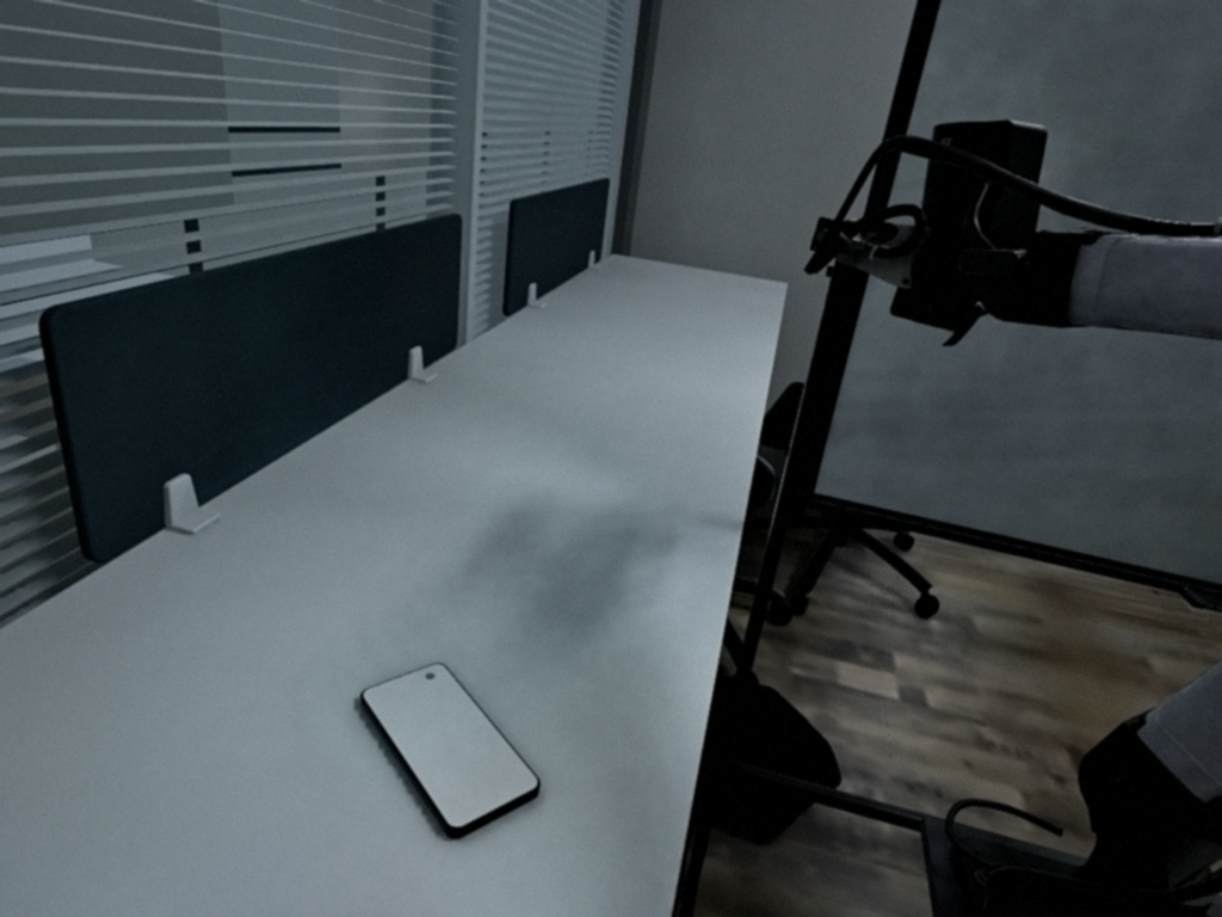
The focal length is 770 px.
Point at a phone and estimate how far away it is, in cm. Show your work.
Pixel: (473, 783)
Endpoints: (405, 773), (489, 718)
Apparent span = √((489 - 405)² + (773 - 718)²) = 100 px
Real span ≈ 7.6 cm
Depth = focal length · real span / apparent span = 770 · 7.6 / 100 = 58.5 cm
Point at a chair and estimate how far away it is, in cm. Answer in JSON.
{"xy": [838, 539], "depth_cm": 229.3}
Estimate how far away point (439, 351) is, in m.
1.408
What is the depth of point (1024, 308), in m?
0.492
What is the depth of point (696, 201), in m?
2.534
